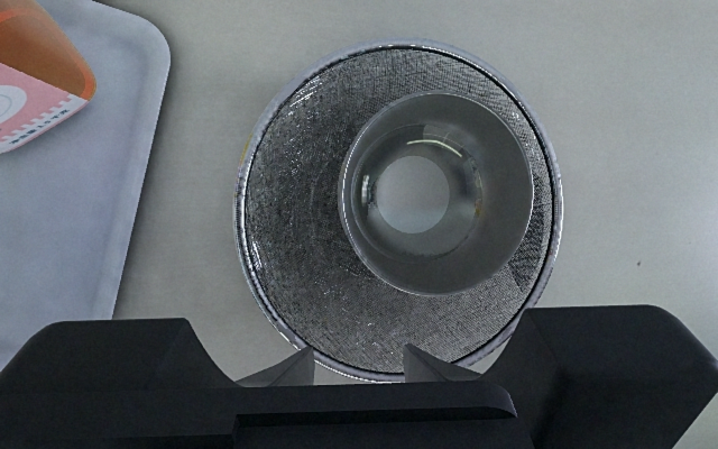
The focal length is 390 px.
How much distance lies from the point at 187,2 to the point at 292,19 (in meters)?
0.07

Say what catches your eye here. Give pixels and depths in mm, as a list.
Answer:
- large silver container (245, 250): 226 mm
- grey bowl (399, 200): 290 mm

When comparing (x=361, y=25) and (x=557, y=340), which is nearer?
(x=557, y=340)

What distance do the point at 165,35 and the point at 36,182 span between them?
133 millimetres

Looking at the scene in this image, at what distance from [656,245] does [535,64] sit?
0.724 feet

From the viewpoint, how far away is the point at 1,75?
0.573 feet

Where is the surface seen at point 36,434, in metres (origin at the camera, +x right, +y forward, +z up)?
(-0.031, 0.038, -0.020)

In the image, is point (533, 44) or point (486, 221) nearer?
point (486, 221)

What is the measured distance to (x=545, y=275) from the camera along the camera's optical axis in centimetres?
27.1

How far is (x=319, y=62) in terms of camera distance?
0.750 feet

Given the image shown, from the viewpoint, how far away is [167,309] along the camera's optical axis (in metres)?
0.29

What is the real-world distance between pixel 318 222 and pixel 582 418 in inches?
10.33

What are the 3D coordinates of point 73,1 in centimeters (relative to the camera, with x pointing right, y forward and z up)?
(-18.3, 25.2, 14.3)

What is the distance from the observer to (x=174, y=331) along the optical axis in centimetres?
5.0

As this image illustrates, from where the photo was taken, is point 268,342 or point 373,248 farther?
point 268,342

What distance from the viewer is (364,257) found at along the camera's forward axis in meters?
0.25

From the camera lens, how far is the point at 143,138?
26.8 centimetres

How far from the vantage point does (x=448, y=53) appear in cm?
24.7
